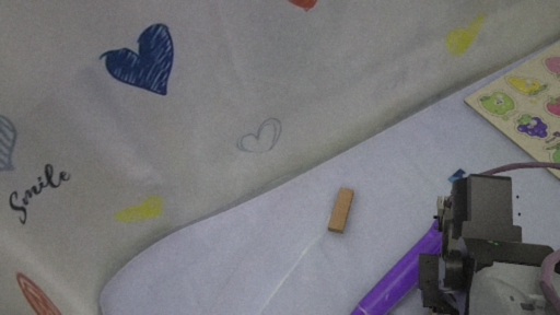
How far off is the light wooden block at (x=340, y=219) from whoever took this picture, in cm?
68.0
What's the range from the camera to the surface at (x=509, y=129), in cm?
73.3
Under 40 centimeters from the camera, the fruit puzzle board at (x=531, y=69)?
No
